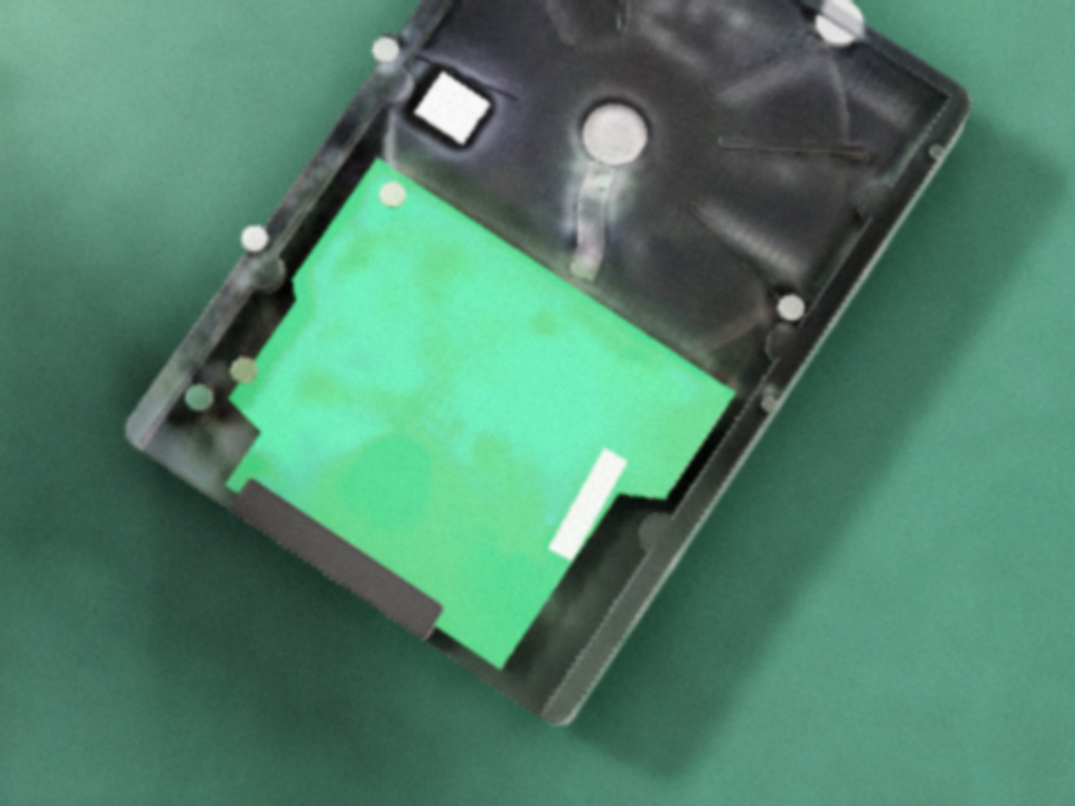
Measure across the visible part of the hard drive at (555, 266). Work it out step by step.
Real size ≈ 10.3 cm
Edges: (336, 120), (776, 414)
Size in pixels = √((776 − 336)² + (414 − 120)²) = 529 px
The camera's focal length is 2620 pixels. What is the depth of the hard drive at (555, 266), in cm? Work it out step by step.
Distance = focal length × real size / size in pixels = 2620 × 10.3 / 529 = 51.0 cm
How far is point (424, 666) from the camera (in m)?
0.519
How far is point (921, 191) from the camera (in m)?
0.526
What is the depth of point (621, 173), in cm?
51.0
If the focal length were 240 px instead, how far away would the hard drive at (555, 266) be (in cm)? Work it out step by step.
Distance = focal length × real size / size in pixels = 240 × 10.3 / 529 = 4.7 cm
